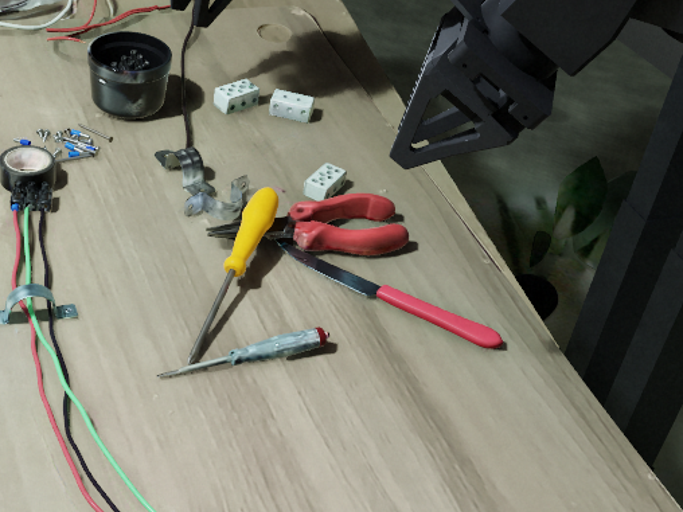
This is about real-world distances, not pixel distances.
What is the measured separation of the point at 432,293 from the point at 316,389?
0.15 m

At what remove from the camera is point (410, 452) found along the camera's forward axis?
756 mm

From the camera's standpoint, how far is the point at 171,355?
79.3 cm

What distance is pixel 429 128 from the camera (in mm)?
732

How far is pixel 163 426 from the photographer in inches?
29.10

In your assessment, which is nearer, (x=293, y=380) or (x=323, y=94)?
(x=293, y=380)

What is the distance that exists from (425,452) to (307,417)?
0.08m

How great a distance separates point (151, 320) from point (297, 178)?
227mm

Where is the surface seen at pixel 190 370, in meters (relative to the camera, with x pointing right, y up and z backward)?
(-0.103, -0.078, -0.778)

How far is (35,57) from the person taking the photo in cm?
108.0

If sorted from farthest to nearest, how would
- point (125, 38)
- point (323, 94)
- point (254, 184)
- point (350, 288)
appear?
1. point (323, 94)
2. point (125, 38)
3. point (254, 184)
4. point (350, 288)

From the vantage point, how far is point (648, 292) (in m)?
1.41

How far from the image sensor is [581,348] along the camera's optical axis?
1461mm

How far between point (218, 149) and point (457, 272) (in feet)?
0.79

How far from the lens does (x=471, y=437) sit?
2.544 feet

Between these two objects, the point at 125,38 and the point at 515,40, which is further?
the point at 125,38

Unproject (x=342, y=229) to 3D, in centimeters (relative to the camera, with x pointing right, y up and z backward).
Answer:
(0.0, 2.1, -90.6)
